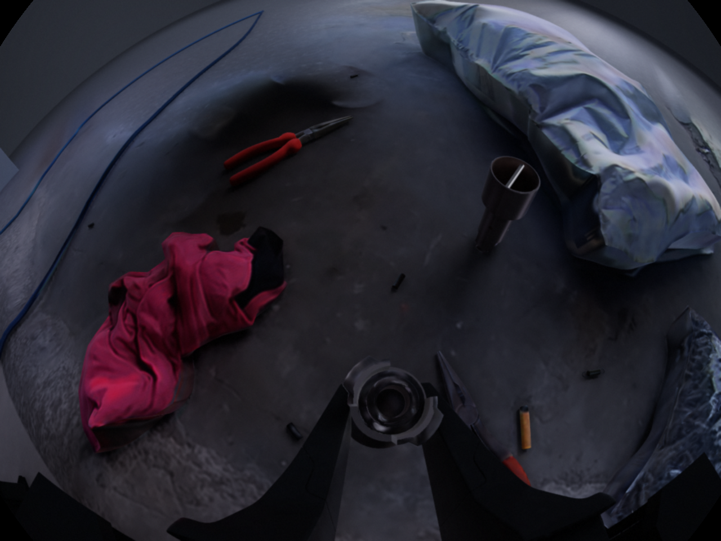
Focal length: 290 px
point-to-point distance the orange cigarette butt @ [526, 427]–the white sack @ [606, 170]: 23.0 centimetres
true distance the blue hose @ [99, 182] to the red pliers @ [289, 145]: 45.7 centimetres
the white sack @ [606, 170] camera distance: 18.4 centimetres
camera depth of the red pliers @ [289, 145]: 36.2 centimetres
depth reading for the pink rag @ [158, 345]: 21.5 centimetres
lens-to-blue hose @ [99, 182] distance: 42.2 centimetres
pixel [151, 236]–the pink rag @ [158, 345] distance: 19.9 centimetres
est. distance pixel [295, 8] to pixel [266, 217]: 149.8 centimetres
